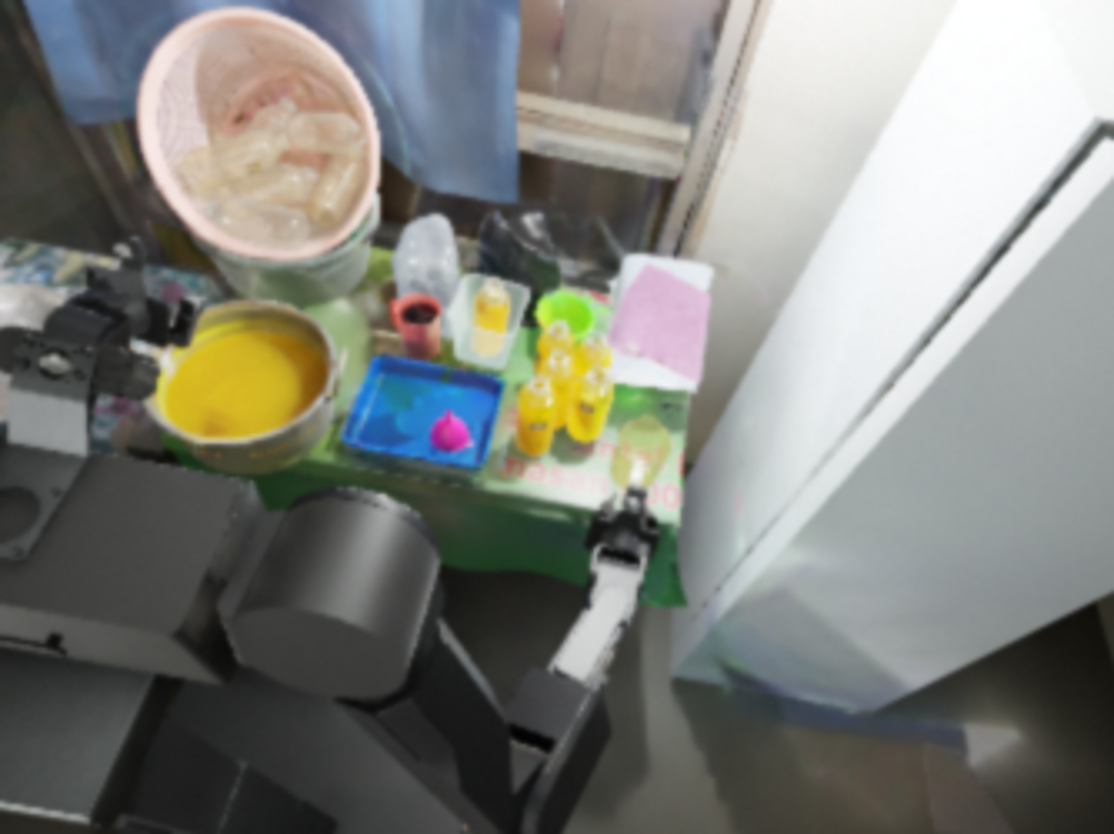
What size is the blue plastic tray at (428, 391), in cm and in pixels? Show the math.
Physical size ≈ 24.0 cm
Edge pixels: (357, 398), (496, 425)
Size in pixels = √((496 − 357)² + (425 − 398)²) = 142 px
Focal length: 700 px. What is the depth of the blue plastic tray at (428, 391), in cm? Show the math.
Depth = focal length × physical size ÷ size in pixels = 700 × 24.0 ÷ 142 = 118.3 cm
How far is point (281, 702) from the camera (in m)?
1.403
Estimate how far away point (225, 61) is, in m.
1.160
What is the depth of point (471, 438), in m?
1.198
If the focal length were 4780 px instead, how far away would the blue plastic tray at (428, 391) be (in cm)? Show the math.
Depth = focal length × physical size ÷ size in pixels = 4780 × 24.0 ÷ 142 = 807.9 cm
